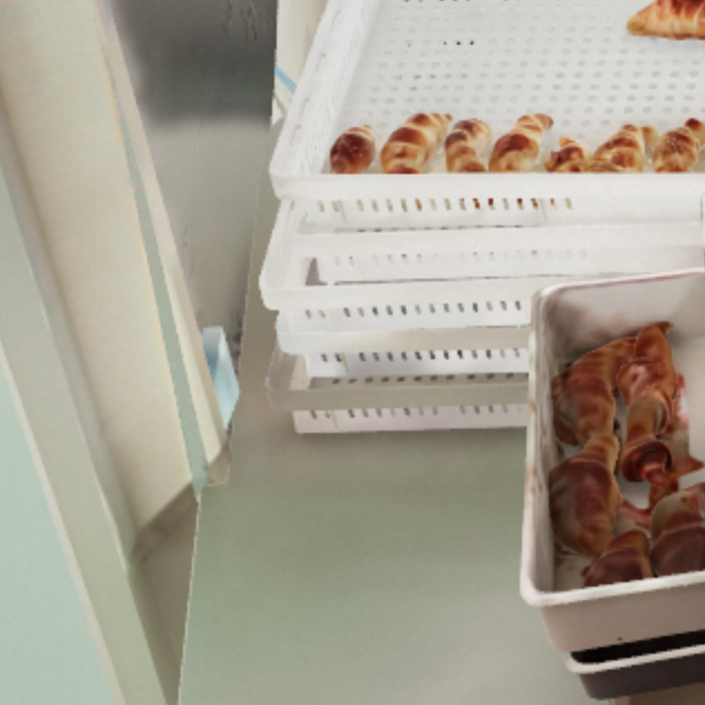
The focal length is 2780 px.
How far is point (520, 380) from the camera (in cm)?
239.2
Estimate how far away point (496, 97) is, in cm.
239.8
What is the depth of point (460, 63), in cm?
244.3
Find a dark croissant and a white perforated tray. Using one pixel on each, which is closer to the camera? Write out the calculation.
Dark croissant: pixel (590, 503), depth ~ 197.3 cm
White perforated tray: pixel (340, 27), depth ~ 242.5 cm
Depths: 197.3 < 242.5
Answer: dark croissant
